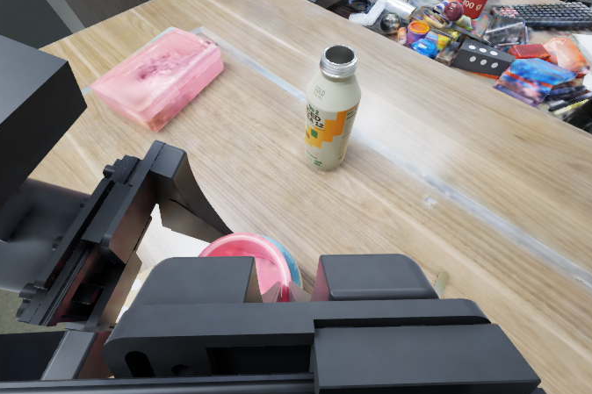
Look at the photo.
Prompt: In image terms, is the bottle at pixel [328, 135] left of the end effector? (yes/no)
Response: No

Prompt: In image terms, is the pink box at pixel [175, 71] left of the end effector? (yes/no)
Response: Yes

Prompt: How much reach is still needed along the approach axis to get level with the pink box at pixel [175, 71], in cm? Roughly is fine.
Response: 38

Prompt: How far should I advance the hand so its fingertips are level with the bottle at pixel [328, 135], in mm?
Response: 203

